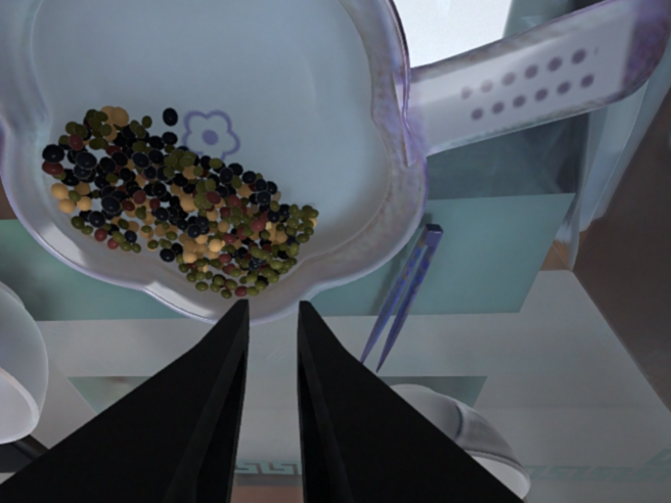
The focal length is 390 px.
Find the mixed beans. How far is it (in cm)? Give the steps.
Pixel: (153, 168)
Edges: (53, 143), (292, 266)
Apparent size = sqrt((292 - 53)**2 + (266 - 143)**2) = 269 px
Real size ~ 10.1 cm
Depth = focal length * real size / apparent size = 390 * 10.1 / 269 = 14.6 cm
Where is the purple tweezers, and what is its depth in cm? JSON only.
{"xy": [432, 239], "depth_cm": 17.1}
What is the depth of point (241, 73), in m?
0.13
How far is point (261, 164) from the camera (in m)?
0.16
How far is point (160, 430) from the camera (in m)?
0.05
